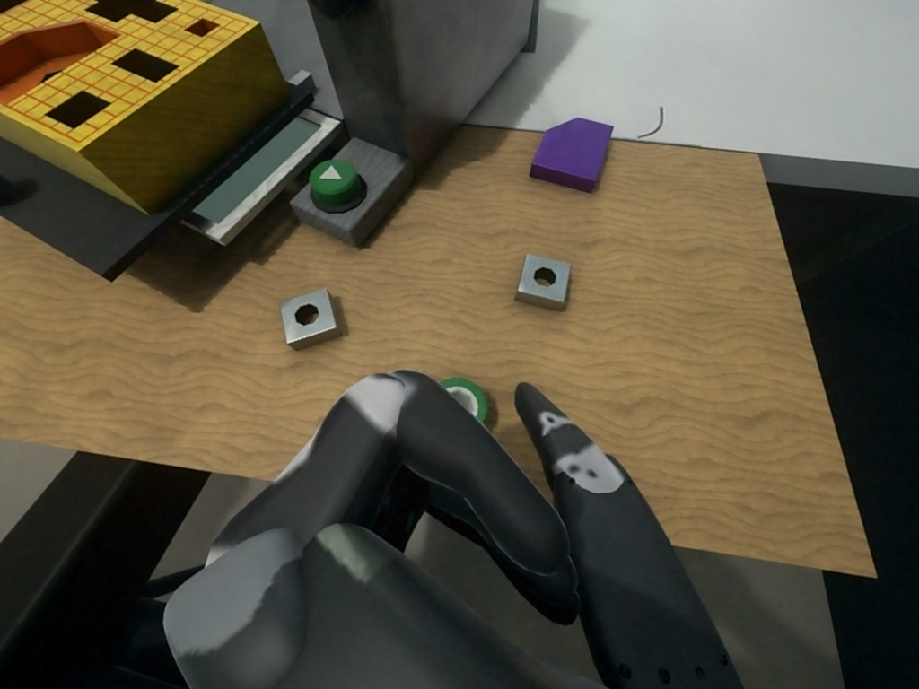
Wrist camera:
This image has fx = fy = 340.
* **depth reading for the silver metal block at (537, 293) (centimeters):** 19
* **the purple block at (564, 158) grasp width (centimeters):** 5
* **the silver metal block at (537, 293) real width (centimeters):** 3
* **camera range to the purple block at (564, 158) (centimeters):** 24
